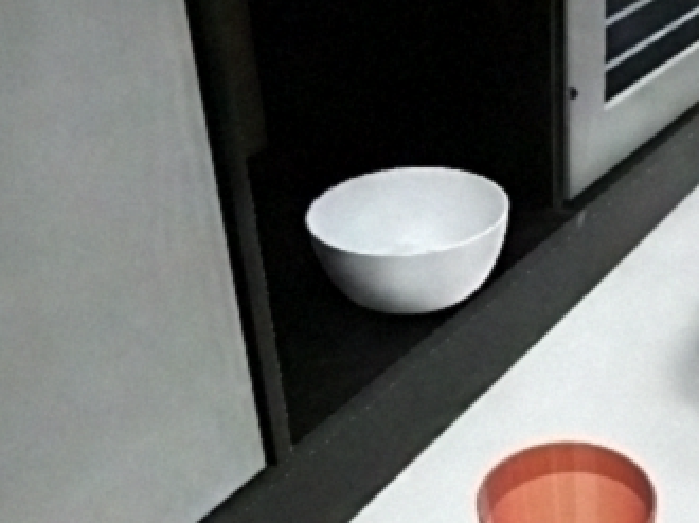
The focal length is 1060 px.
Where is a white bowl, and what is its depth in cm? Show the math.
Pixel: (420, 263)
Endpoints: (311, 240), (504, 240)
Size in the image = 504 - 311 = 193 px
Physical size: about 10.7 cm
Distance from the camera = focal length * physical size / size in the image = 1060 * 10.7 / 193 = 58.8 cm
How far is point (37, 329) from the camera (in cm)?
36.3
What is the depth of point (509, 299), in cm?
66.4
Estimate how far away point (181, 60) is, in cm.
39.0
